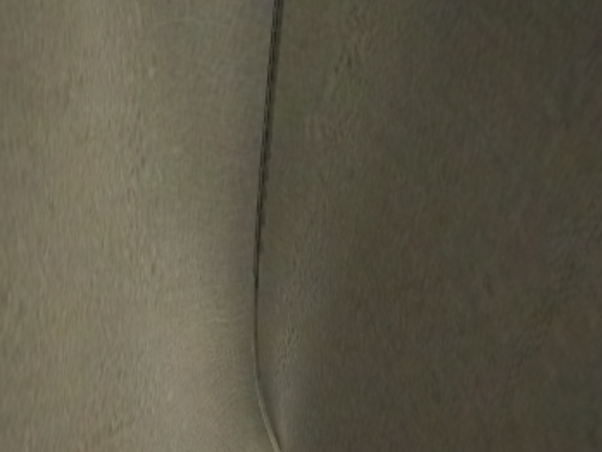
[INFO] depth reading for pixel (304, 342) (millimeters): 318
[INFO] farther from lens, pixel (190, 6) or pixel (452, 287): pixel (190, 6)
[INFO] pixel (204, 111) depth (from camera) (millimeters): 324
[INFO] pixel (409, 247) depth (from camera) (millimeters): 242
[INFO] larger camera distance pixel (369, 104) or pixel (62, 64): pixel (369, 104)
